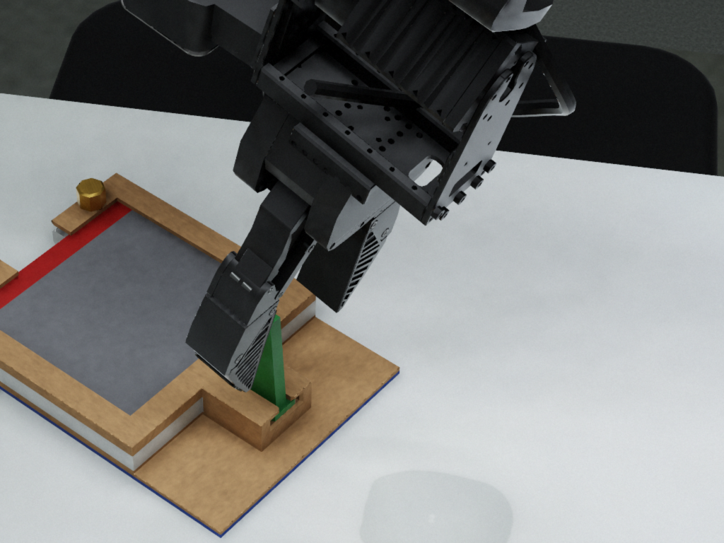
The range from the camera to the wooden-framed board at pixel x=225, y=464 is 1.031 m.
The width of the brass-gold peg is 0.016 m.
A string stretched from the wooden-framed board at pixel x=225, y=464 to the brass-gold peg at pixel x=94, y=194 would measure 0.186 m.
